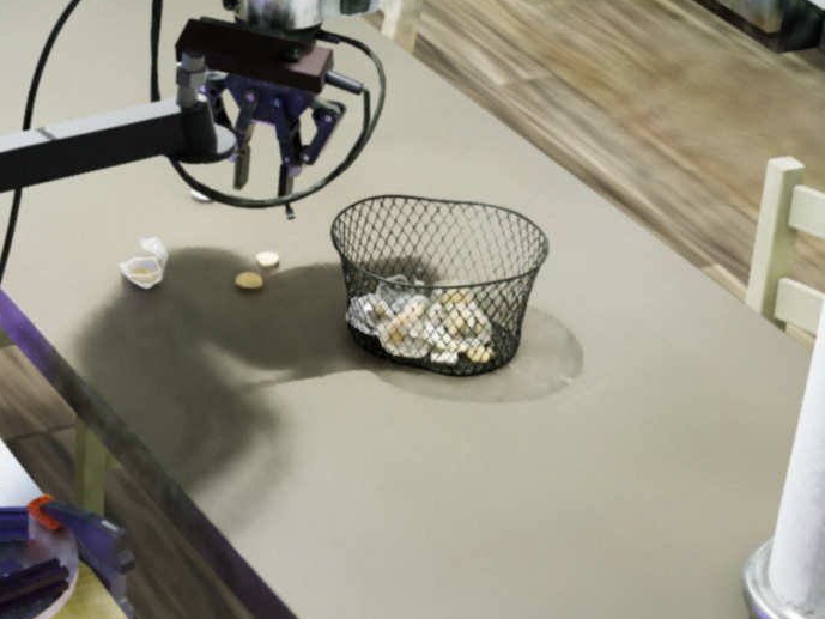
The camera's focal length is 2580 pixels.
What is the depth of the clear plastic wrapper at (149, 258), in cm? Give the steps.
Real size ~ 4.4 cm
Opposite edges: (132, 281), (161, 244)
Apparent size = sqrt((161 - 132)**2 + (281 - 244)**2) = 47 px
Distance = focal length * real size / apparent size = 2580 * 4.4 / 47 = 241.5 cm
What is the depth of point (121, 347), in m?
2.297
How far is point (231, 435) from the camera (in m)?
2.187
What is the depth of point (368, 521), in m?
2.092
